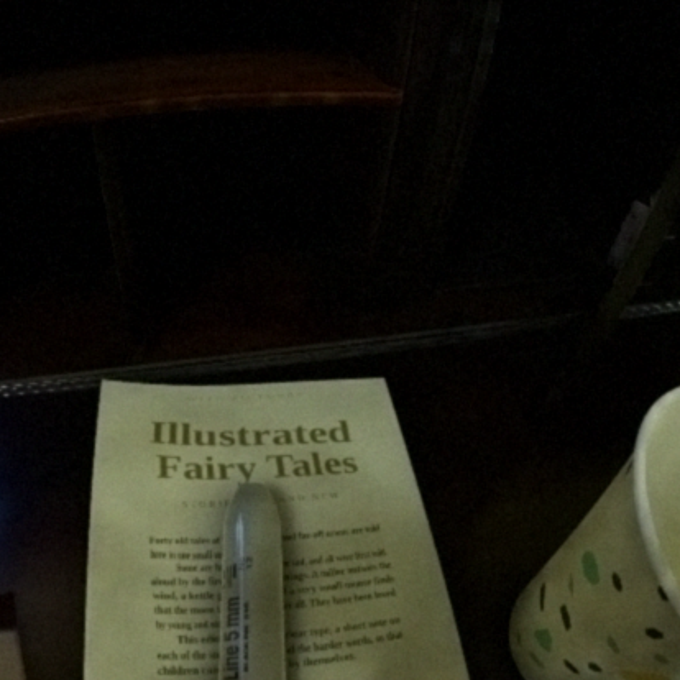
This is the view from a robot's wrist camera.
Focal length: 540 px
If I drew a straight line from pixel <588, 181> to the grey marker located at <238, 670>, how long would it be? Answer: 38.3 centimetres.
Camera distance of the grey marker located at <238, 670>? Answer: 13.5 centimetres.
Which one is closer to the lens, pixel <192, 419> or pixel <337, 601>, in this image? Answer: Pixel <337, 601>.
between pixel <275, 196> and pixel <219, 12> which is further from camera Answer: Pixel <275, 196>.
Guess how far pixel <588, 181> is from the lens. Answer: 36.9 centimetres.
Which is at less depth: pixel <163, 119> or pixel <280, 0>? Answer: Pixel <280, 0>.
Quick check: how far is pixel <337, 601> from pixel <163, 119>? Answer: 39.5 centimetres.
